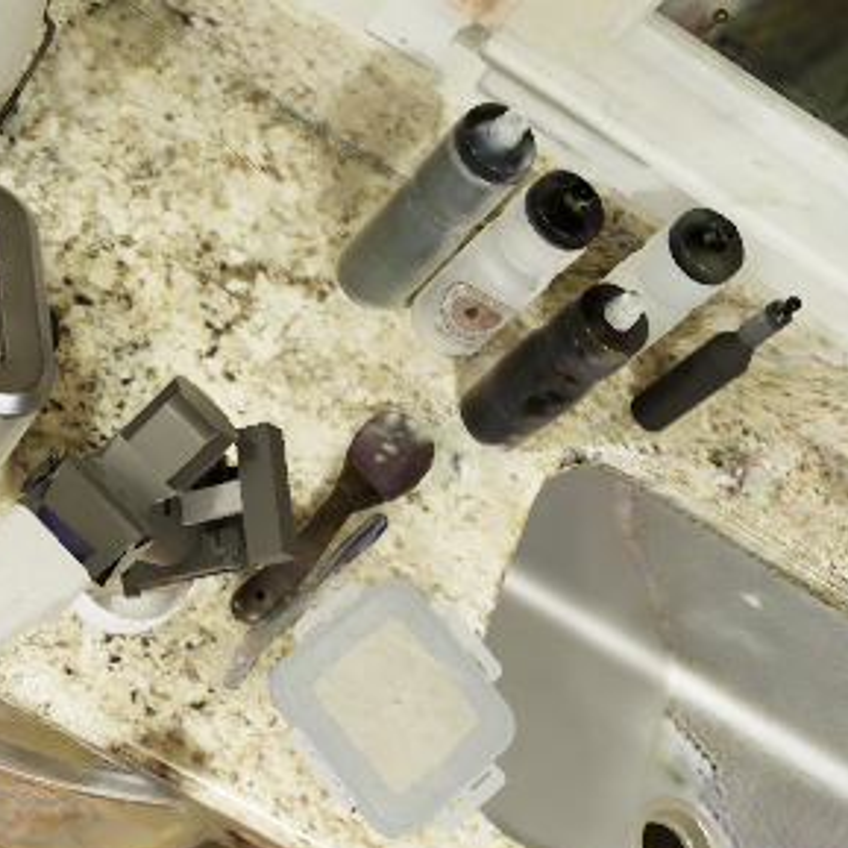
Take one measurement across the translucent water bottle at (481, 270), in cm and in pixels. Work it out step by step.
Real size ≈ 7.1 cm
Opposite edges: (461, 249), (518, 310)
Apparent size = √((518 - 461)² + (310 - 249)²) = 83 px
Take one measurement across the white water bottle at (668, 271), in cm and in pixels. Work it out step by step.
Real size ≈ 7.1 cm
Opposite edges: (645, 243), (698, 307)
Apparent size = √((698 - 645)² + (307 - 243)²) = 83 px
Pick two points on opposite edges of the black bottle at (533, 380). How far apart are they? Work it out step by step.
Real size ≈ 7.4 cm
Opposite edges: (508, 349), (562, 416)
Apparent size = √((562 - 508)² + (416 - 349)²) = 86 px
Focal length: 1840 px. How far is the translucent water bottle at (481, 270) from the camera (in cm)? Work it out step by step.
Depth = focal length × real size / apparent size = 1840 × 7.1 / 83 = 157.4 cm
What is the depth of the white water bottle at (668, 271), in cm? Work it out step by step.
Depth = focal length × real size / apparent size = 1840 × 7.1 / 83 = 157.4 cm
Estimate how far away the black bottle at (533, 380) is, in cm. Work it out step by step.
Depth = focal length × real size / apparent size = 1840 × 7.4 / 86 = 158.3 cm
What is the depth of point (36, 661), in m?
1.40
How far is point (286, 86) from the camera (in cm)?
167.1
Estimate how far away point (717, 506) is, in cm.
172.2
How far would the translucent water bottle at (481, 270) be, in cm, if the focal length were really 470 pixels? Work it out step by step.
Depth = focal length × real size / apparent size = 470 × 7.1 / 83 = 40.2 cm
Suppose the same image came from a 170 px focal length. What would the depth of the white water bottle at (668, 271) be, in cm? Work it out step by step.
Depth = focal length × real size / apparent size = 170 × 7.1 / 83 = 14.5 cm
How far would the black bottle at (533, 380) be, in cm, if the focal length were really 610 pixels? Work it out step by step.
Depth = focal length × real size / apparent size = 610 × 7.4 / 86 = 52.5 cm
